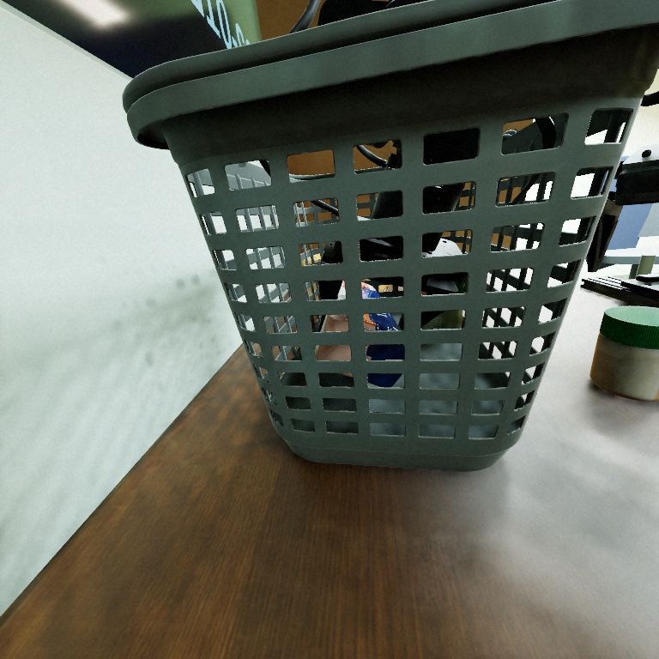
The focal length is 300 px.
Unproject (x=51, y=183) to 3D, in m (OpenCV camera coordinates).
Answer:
(-0.216, -0.114, 0.231)

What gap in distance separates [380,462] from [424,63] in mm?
256

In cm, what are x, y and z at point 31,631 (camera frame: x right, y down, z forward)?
(-17.6, 17.8, 17.5)

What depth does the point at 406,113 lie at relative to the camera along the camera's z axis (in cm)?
13.7

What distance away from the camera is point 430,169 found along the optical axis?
0.478 feet

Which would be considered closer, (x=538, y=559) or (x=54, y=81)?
(x=538, y=559)

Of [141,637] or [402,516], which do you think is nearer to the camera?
[141,637]

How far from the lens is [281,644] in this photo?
0.16m

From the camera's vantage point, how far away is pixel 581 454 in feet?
0.83

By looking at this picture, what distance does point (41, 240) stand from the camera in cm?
22.1

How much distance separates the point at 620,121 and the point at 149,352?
415 millimetres

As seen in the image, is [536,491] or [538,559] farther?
[536,491]

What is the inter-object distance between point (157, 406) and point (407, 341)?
0.957 ft

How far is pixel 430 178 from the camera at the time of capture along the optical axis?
0.483 ft

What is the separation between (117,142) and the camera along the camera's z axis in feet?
0.98

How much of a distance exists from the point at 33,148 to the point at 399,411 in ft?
1.19

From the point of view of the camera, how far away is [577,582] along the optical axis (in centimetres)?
17.2

